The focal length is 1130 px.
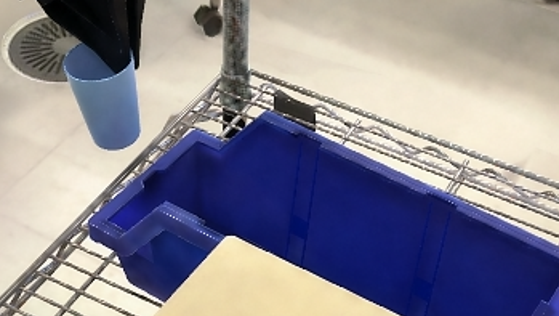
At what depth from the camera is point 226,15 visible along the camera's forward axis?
1.088m

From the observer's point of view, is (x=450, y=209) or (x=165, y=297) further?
(x=165, y=297)

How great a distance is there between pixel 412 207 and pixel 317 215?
0.095 metres

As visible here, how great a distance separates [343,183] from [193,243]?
0.138m

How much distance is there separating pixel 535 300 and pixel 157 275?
29.3cm

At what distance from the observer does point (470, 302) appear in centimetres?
87.1

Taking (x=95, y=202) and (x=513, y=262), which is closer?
(x=513, y=262)

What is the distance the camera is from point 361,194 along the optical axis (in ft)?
2.892

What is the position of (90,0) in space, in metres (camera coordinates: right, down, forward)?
(-0.131, -0.109, 0.794)

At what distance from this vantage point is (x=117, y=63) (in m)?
0.821

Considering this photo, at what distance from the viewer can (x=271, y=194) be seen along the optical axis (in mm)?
940

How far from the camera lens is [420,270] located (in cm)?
88.5

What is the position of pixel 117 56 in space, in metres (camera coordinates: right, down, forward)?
(-0.115, -0.072, 0.817)

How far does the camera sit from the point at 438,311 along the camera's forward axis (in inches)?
35.22

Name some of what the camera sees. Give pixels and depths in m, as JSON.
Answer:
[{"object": "light blue cup", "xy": [101, 103], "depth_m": 0.809}]

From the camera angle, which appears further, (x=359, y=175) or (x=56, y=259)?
(x=56, y=259)

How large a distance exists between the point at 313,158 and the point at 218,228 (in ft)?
0.460

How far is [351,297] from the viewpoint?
0.652 metres
